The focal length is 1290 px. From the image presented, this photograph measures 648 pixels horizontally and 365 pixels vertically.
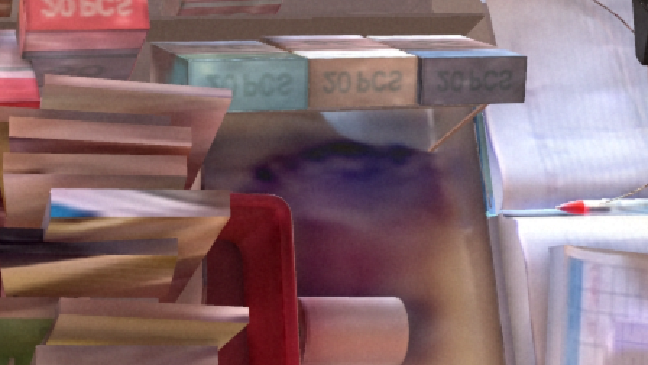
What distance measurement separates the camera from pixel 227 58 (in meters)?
0.57

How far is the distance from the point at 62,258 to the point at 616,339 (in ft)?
1.13

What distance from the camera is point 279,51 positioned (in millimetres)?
606

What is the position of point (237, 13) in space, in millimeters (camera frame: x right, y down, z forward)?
(-45, -88, 677)

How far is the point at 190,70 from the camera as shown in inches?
22.14

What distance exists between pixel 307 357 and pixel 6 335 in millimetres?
207

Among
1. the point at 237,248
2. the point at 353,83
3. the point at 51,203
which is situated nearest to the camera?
the point at 51,203

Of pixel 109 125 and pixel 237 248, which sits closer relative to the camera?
pixel 109 125

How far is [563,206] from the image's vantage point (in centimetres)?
76.5

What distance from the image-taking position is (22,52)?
1.924ft

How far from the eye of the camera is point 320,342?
26.90 inches

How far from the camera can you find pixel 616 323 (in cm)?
72.6

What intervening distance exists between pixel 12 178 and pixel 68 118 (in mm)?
33

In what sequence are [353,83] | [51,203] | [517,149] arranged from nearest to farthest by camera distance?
1. [51,203]
2. [353,83]
3. [517,149]

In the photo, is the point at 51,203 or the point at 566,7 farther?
the point at 566,7

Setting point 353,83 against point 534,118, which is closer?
point 353,83

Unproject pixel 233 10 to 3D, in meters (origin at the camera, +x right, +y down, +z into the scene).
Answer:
(-0.047, -0.089, 0.673)

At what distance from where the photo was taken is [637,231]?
76.0 centimetres

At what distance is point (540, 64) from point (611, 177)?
8.3 centimetres

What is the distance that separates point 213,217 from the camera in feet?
1.66

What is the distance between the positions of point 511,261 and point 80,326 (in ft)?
1.07

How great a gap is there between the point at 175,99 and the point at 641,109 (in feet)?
1.29

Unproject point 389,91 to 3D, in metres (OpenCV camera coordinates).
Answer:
(0.031, -0.042, 0.606)
